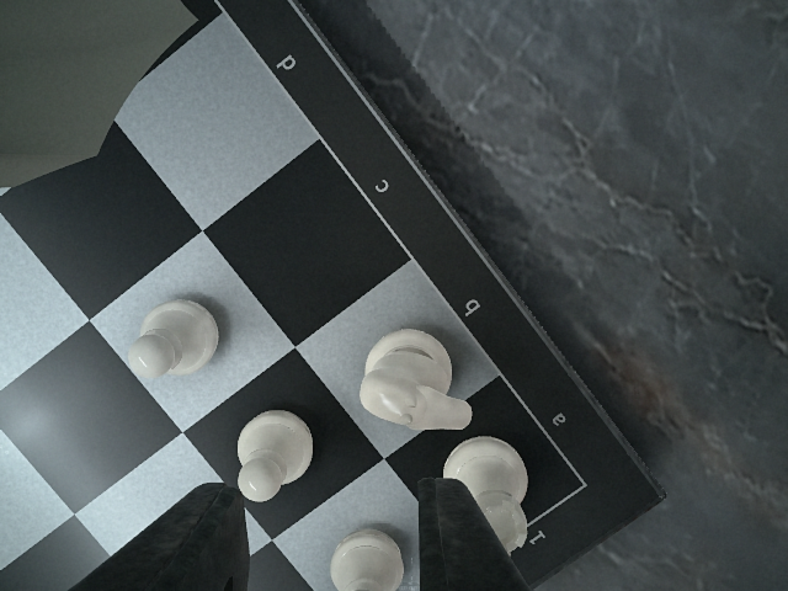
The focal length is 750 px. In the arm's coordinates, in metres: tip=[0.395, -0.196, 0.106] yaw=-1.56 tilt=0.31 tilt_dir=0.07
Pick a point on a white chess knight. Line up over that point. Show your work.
White chess knight: at (419, 395)
Where the gripper would land: (358, 398)
Error right in the picture: about 0.012 m
Error up in the picture: about 0.010 m
Picture right, in the arm's axes = (cos(yaw), sin(yaw)) = (cos(-1.56), sin(-1.56)) = (0.011, -1.000)
Picture up, in the arm's axes = (-sin(yaw), cos(yaw)) = (1.000, 0.011)
Move = error right * picture right + error up * picture up = 0.012 * (0.011, -1.000) + 0.010 * (1.000, 0.011) = (0.010, -0.012) m
Target = tip + move = (0.395, -0.196) + (0.010, -0.012) = (0.405, -0.208) m
Distance to move = sqrt(0.010^2 + (-0.012)^2) = 0.016 m
Already lined up (within 0.02 m)? 0.016 < 0.02, so yes
